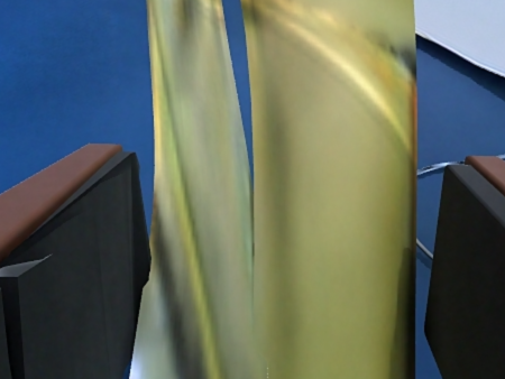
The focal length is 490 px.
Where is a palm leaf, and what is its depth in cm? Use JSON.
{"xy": [308, 341], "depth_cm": 6.1}
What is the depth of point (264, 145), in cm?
6.9
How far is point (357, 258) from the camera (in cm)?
6.5
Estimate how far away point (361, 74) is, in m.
0.074
